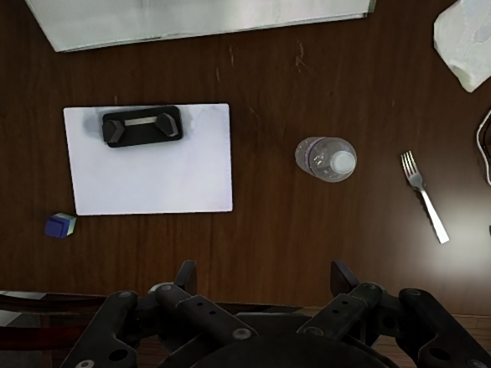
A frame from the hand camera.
The lateral offset of the white board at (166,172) from the gripper fingertips is 16.2 centimeters left.
Counting only the direction the gripper points, the white board is ahead of the jaw tips by 37.1 centimeters.
Right now, the water bottle at (314,155) is 24.8 centimeters from the gripper tips.
The end effector reaches point (284,57) with its fingertips after moving 5.6 centimeters right, 24.0 centimeters up and 37.4 centimeters forward.
The axial distance from the jaws to point (258,7) is 28.8 centimeters.
In image space, the end effector points at the white board after moving up.
To be aimed dead at point (258,7), I should move in my camera view up.
